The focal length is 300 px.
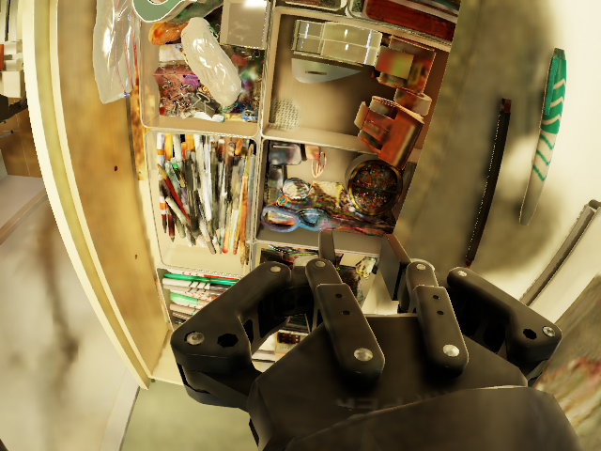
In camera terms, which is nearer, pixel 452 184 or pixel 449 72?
pixel 449 72

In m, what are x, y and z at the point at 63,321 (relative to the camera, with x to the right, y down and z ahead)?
(-0.689, 0.280, 0.660)

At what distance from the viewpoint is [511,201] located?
20.7 centimetres

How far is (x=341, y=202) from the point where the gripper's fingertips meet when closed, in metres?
0.27

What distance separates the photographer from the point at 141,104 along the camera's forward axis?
307mm

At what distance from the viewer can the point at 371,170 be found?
1.238 ft

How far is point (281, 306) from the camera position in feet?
0.40

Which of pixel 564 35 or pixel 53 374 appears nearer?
pixel 564 35

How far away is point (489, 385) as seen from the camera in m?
0.07

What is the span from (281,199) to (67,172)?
0.954 ft

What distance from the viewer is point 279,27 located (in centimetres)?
30.5

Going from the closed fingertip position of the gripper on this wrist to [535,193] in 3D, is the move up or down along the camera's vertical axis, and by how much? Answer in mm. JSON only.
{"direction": "up", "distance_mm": 38}

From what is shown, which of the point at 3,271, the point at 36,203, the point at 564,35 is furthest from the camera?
the point at 36,203

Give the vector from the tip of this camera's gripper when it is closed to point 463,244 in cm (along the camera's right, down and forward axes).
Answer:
(10.8, 0.4, 6.2)

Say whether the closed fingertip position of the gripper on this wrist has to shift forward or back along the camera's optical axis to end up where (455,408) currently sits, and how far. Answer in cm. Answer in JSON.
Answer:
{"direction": "back", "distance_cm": 13.6}

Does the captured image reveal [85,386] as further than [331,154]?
Yes

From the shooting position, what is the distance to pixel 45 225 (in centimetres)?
95.7

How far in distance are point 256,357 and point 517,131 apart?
0.63 m

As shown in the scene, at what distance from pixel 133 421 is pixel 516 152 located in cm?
78.7

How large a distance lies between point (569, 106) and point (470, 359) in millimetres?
220

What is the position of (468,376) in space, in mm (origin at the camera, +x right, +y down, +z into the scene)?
(47, 42, 69)

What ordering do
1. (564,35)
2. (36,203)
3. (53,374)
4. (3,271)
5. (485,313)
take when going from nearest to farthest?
(485,313)
(564,35)
(53,374)
(3,271)
(36,203)

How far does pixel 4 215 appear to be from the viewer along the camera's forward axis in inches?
36.31

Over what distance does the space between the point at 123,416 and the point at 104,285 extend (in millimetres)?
361

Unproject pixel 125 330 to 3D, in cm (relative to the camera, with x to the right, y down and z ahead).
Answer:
(-30.5, 18.2, 44.5)

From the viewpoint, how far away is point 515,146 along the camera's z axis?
0.590 ft

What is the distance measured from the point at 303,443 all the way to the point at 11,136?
1.94 metres
